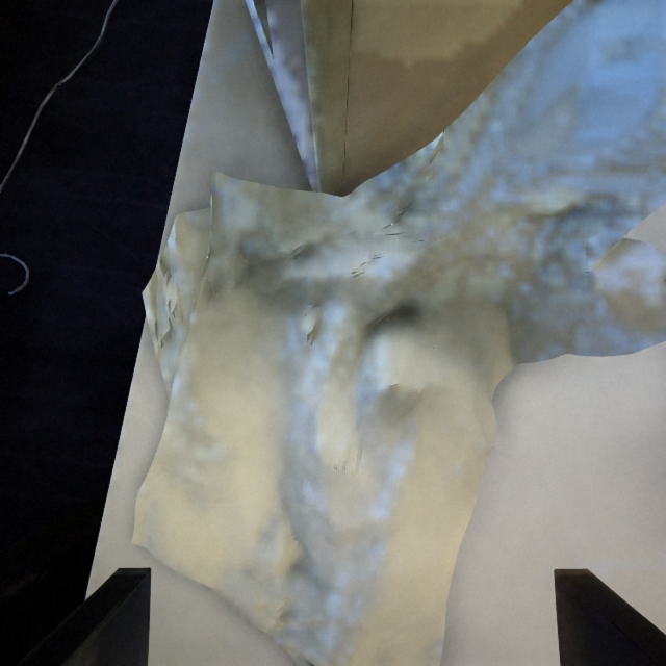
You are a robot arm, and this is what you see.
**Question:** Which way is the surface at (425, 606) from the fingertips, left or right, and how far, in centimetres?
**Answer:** Just about 2.7cm to the right.

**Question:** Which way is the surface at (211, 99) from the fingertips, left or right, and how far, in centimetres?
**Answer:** Just about 6.1cm to the left.

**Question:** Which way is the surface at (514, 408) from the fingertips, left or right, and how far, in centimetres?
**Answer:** Just about 7.5cm to the right.

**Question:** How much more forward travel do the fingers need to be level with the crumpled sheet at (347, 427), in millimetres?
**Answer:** Approx. 16mm.

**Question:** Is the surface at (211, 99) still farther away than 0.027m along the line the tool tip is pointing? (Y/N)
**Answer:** Y

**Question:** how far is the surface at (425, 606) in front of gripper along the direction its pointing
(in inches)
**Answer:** Close to 0.9in.

